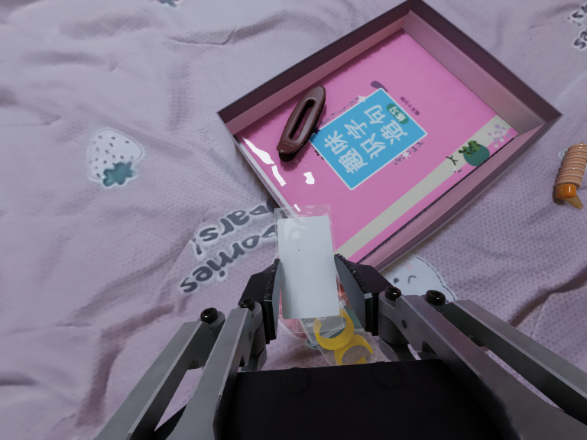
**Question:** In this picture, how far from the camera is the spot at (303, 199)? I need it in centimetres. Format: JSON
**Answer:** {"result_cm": 22.5}

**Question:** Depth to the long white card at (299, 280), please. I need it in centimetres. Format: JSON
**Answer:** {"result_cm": 12.9}

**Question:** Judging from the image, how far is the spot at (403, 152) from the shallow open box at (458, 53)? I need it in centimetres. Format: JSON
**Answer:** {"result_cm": 15.5}

